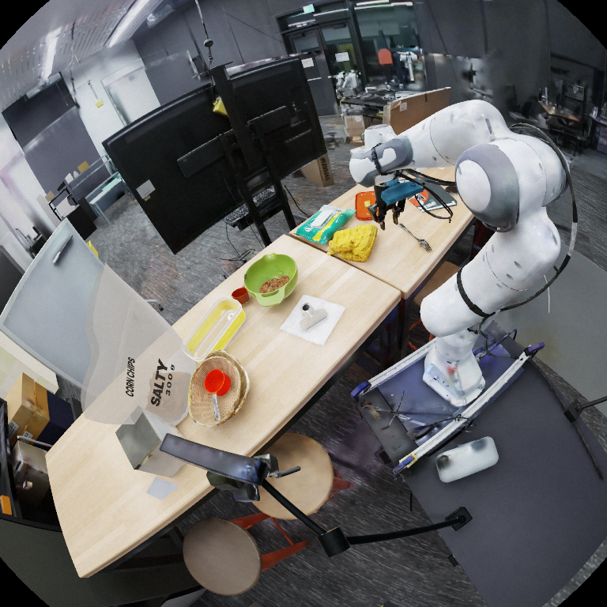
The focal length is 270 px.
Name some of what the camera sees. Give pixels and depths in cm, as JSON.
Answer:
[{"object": "yellow cloth", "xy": [360, 246], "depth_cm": 91.8}, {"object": "stool", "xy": [213, 555], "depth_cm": 66.1}, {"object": "corn chips bag", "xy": [135, 348], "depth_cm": 61.3}, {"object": "white napkin", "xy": [326, 326], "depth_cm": 80.7}]

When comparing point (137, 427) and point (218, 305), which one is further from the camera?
point (218, 305)

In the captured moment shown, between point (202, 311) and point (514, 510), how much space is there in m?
1.266

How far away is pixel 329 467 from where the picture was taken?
822mm

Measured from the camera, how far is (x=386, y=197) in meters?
0.690

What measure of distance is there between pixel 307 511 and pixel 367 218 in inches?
45.05

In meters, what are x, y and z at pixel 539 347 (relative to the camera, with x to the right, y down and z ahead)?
(0.782, 0.145, 0.658)

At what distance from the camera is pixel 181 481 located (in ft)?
1.936

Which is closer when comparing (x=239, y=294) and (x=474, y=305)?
(x=474, y=305)

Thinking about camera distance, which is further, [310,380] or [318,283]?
[318,283]

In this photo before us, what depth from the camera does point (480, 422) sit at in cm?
66.2

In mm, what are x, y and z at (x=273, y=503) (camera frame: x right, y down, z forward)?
(-104, 700, 775)

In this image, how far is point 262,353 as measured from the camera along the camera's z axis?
80.5 centimetres

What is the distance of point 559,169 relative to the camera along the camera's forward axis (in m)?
0.226

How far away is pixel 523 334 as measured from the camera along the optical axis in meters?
1.493

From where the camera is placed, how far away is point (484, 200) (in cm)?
26.5

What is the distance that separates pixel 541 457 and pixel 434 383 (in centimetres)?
46.0

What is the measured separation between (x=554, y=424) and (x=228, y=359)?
1077 millimetres
